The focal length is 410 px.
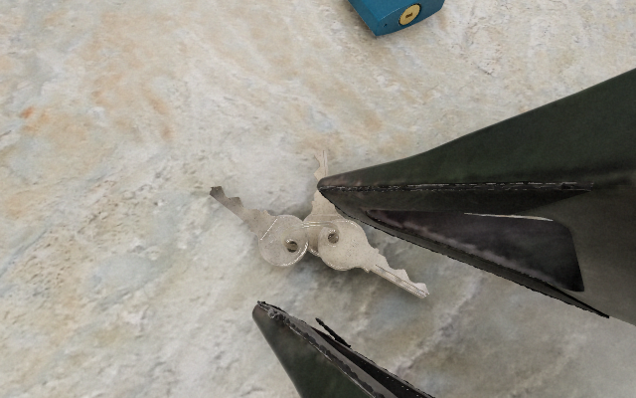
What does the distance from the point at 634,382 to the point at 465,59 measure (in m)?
0.14

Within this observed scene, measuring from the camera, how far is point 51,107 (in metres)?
0.16

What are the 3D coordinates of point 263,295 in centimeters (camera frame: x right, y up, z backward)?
(-1.8, -3.3, -14.0)

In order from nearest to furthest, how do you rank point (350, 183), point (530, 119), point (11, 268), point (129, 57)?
point (530, 119) < point (350, 183) < point (11, 268) < point (129, 57)

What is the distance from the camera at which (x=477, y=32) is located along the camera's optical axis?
0.617 feet

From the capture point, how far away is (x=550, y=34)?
190 mm

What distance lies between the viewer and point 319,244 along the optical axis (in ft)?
0.46

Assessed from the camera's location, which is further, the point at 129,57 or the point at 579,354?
the point at 129,57

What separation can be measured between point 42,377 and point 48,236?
0.05 metres

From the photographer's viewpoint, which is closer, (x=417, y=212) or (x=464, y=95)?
(x=417, y=212)

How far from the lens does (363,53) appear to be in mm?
180

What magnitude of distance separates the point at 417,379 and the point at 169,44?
6.42 inches

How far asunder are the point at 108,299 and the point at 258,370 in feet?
0.18

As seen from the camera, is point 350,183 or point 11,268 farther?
point 11,268

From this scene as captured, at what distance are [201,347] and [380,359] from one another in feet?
0.19

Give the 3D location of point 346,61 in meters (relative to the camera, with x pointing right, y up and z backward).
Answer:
(0.012, 0.060, -0.178)

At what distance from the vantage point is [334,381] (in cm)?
6.4

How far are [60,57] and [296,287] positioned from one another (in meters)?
0.14

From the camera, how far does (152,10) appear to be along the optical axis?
182 millimetres

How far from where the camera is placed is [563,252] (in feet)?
0.30

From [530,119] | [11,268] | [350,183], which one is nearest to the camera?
[530,119]

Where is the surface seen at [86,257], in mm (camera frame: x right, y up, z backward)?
(-79, -20, -141)

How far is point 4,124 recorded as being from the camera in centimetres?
15.8
